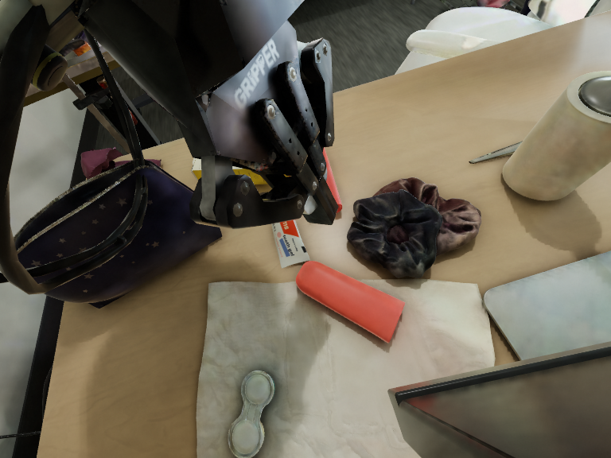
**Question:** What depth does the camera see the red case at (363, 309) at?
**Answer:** 27 centimetres

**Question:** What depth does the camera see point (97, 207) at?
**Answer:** 22 centimetres

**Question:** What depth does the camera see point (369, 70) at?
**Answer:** 169 centimetres

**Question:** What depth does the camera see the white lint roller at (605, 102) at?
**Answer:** 24 centimetres

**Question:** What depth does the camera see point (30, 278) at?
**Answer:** 11 centimetres

